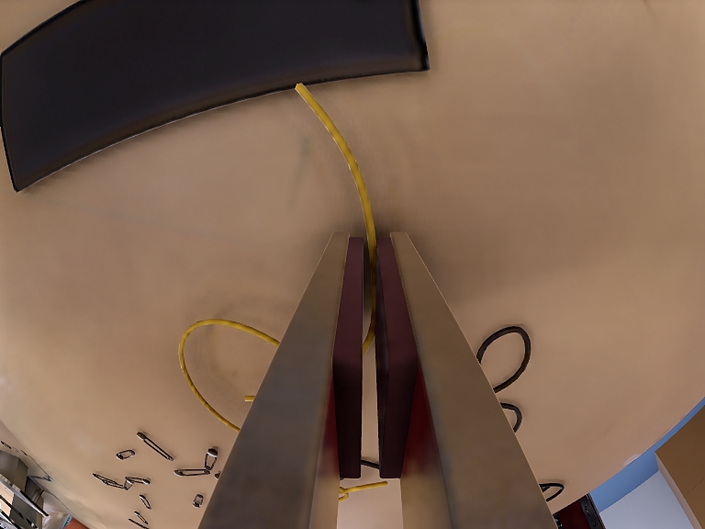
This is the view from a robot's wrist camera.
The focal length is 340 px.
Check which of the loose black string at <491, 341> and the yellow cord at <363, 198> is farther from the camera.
The loose black string is the farther one.

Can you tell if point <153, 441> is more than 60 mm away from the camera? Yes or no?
Yes.

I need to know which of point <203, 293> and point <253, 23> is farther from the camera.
Farther: point <203, 293>

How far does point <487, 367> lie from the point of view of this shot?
Estimated at 91 mm.

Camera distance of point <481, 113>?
Approximately 66 mm.

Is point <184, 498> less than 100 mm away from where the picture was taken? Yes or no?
No.

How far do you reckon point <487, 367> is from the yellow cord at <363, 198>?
64 mm or so.

